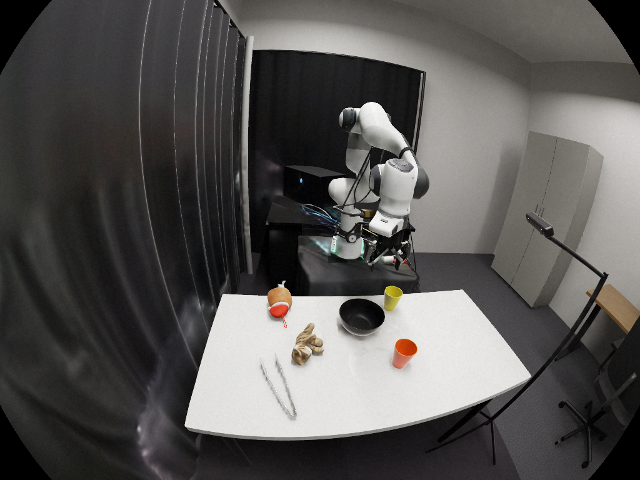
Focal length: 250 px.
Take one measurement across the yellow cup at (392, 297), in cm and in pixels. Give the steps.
Real span ≈ 10.6 cm
Edges: (391, 311), (394, 286)
Span in pixels = sqrt((394 - 391)^2 + (311 - 286)^2) = 25 px
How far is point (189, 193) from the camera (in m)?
1.050
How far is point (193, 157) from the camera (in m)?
1.013
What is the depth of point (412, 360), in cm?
75.4
